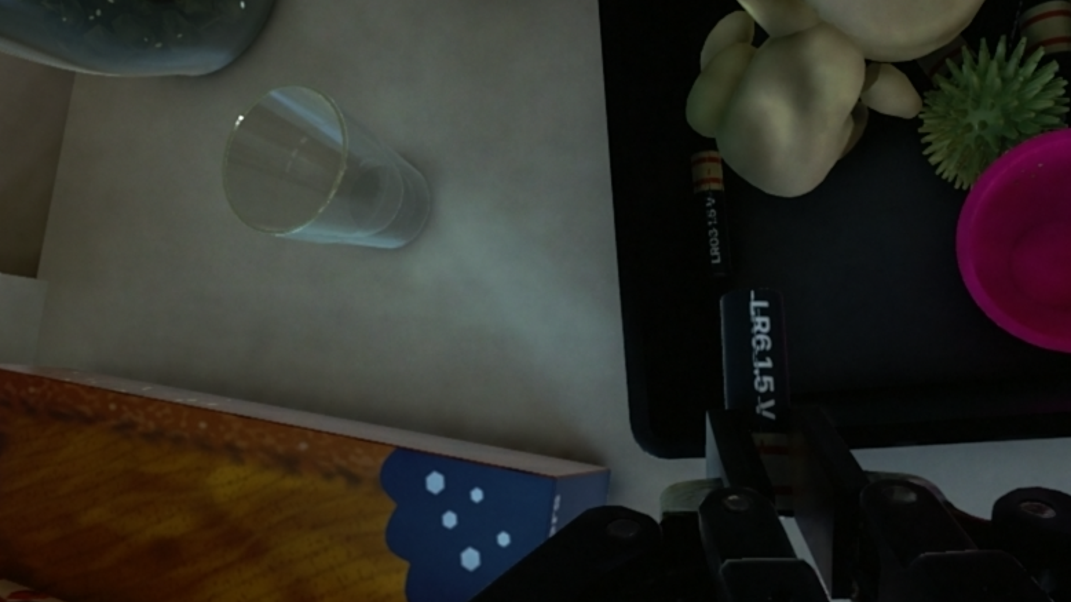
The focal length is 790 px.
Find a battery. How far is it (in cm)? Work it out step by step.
Position in the image: (717, 236)
Endpoints: (704, 147), (716, 278)
Apparent size = sqrt((716 - 704)^2 + (278 - 147)^2) = 132 px
Real size ≈ 4.4 cm
Distance = focal length * real size / apparent size = 790 * 4.4 / 132 = 26.3 cm
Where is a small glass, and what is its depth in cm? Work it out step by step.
Position in the image: (320, 152)
Endpoints: (236, 121), (398, 246)
Apparent size = sqrt((398 - 236)^2 + (246 - 121)^2) = 205 px
Real size ≈ 7.1 cm
Distance = focal length * real size / apparent size = 790 * 7.1 / 205 = 27.4 cm
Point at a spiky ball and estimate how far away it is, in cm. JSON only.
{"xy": [1011, 102], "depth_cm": 21.5}
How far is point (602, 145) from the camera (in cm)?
29.3
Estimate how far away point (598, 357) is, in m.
0.285
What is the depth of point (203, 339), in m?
0.351
